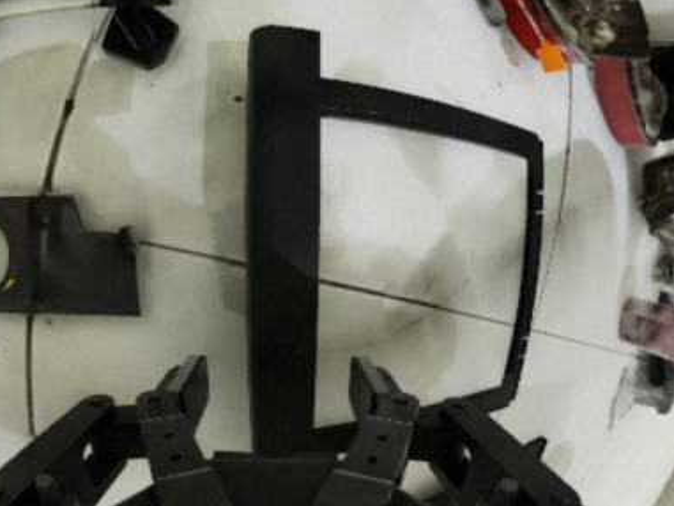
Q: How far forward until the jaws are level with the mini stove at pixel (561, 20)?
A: 7.7 centimetres
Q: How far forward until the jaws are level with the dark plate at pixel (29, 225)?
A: 3.1 centimetres
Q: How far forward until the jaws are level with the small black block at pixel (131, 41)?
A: 3.5 centimetres
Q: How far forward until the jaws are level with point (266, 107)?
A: 1.0 centimetres
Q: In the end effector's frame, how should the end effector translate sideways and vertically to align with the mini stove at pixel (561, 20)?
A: 23.2 centimetres right and 25.2 centimetres up
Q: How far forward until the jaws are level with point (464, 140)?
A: 10.1 centimetres
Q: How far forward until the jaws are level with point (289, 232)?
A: 1.2 centimetres
